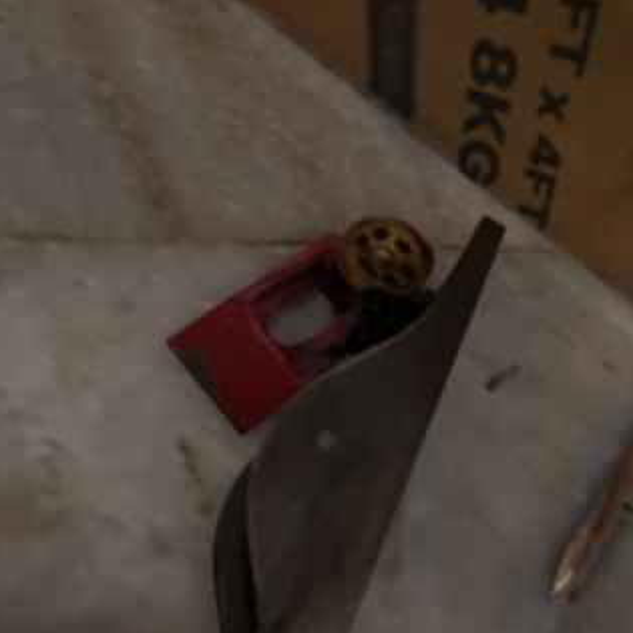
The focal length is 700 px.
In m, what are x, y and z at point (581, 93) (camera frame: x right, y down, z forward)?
(0.095, -0.080, 0.238)

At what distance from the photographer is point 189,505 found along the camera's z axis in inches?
7.86

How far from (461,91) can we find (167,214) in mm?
121

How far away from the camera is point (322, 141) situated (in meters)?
0.279

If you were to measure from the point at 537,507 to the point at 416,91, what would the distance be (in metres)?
0.167

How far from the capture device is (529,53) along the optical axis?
9.45 inches

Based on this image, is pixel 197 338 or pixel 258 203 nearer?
pixel 197 338

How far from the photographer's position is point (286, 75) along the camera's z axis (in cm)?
29.1

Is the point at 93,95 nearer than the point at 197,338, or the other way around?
the point at 197,338

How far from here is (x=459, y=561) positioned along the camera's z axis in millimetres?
211

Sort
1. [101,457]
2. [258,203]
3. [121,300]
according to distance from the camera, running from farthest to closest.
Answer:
[258,203], [121,300], [101,457]

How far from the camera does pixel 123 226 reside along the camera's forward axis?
0.774 ft

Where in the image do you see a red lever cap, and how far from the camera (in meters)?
(246, 390), 0.214 meters

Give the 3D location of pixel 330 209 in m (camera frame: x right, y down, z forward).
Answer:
(0.006, -0.040, 0.263)

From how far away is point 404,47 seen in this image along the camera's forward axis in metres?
0.269

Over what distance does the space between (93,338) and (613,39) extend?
190 mm

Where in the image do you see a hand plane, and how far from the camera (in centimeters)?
[296, 517], 15.5 centimeters

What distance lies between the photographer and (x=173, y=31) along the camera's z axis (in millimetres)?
284

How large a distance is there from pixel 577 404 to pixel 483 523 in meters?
0.063

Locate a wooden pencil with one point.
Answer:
(629, 469)
